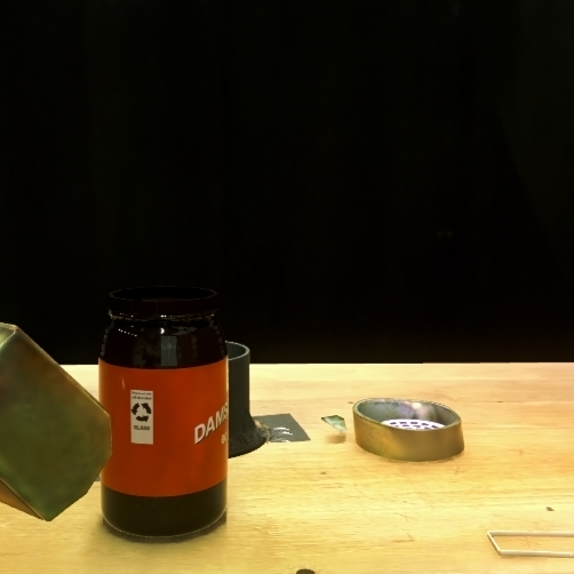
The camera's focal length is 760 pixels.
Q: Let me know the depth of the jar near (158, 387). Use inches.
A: 16 in
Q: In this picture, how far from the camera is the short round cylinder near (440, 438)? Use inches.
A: 21 in
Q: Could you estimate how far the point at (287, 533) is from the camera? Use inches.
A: 17 in
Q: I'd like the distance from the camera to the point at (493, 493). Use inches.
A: 19 in
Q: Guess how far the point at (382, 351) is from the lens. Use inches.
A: 43 in
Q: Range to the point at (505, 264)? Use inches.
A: 43 in
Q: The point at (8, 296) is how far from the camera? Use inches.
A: 41 in
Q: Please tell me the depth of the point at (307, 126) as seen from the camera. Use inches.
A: 42 in
